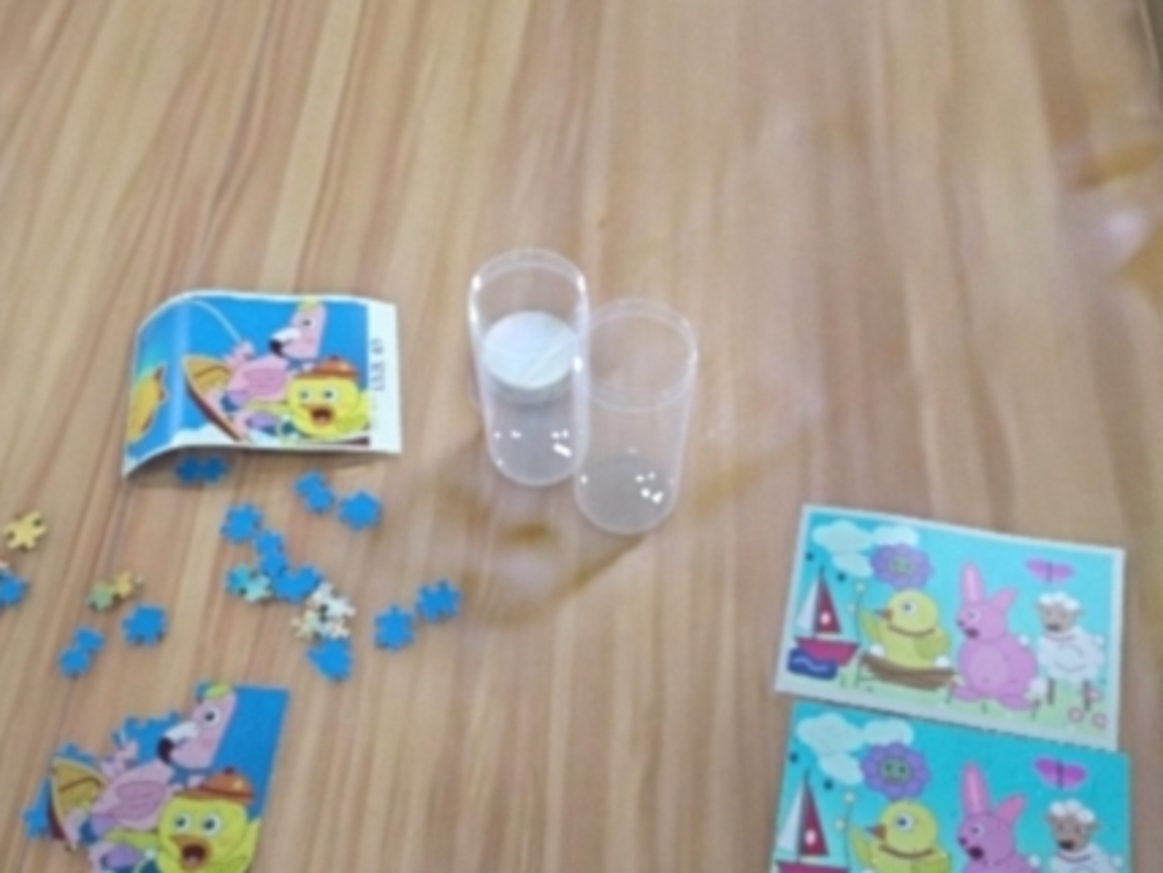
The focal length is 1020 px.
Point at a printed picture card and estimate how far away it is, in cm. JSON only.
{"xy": [1012, 600], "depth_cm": 50.3}
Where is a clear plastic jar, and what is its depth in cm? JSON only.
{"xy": [657, 356], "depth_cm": 47.5}
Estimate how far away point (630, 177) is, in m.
0.638
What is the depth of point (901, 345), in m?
0.574
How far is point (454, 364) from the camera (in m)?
0.579
